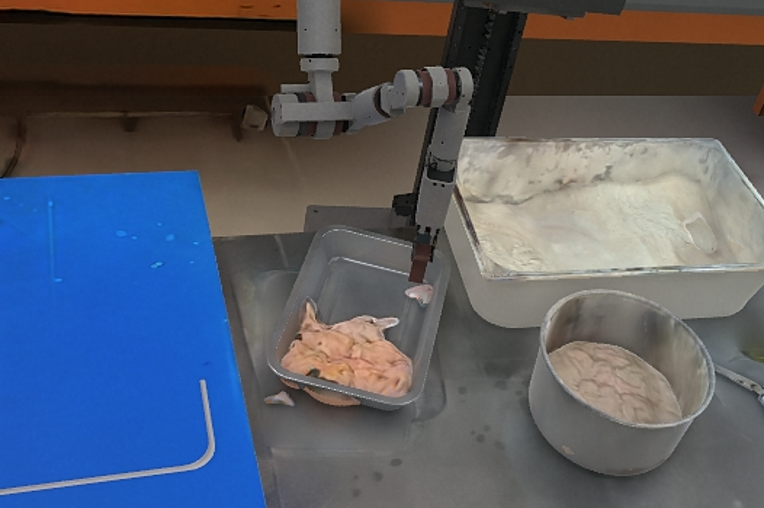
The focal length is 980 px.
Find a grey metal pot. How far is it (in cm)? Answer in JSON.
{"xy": [690, 378], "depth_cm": 135.6}
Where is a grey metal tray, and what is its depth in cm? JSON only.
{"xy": [336, 267], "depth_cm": 149.7}
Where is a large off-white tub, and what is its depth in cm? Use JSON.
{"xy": [551, 170], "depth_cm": 166.4}
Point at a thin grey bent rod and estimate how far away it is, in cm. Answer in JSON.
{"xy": [63, 484], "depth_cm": 102.3}
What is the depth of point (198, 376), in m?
1.167
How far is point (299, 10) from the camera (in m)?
1.504
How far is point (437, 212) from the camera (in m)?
1.328
